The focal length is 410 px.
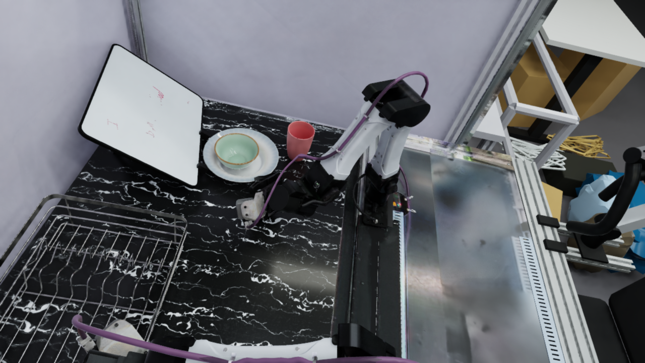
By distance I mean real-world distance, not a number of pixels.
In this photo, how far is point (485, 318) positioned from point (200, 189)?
798 mm

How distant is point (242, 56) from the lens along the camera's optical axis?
50.58 inches

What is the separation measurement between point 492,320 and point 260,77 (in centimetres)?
97.4

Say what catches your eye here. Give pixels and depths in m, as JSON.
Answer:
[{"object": "whiteboard", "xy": [148, 117], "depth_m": 1.073}, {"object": "silver wire dish rack", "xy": [162, 298], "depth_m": 0.815}, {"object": "green bowl", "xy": [234, 148], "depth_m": 1.187}, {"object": "pink cup", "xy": [300, 144], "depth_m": 1.167}]

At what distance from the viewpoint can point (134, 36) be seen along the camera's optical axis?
123.1cm

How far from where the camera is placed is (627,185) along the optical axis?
3.309ft

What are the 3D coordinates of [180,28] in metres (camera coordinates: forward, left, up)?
(1.238, 0.429, 0.461)

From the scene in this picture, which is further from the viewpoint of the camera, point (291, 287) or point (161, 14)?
point (161, 14)

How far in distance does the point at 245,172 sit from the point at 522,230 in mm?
832

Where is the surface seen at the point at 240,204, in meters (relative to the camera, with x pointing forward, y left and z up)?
(0.927, 0.186, -0.052)

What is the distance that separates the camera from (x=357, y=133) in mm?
858

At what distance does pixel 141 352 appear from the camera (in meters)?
0.627

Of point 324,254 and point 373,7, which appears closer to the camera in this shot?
point 324,254

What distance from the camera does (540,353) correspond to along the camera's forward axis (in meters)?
0.973

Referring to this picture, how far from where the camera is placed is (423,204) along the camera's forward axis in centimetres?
121.4

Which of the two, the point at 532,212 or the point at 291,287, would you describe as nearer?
the point at 291,287

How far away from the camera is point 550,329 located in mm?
1022

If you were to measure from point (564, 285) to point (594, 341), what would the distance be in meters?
0.224
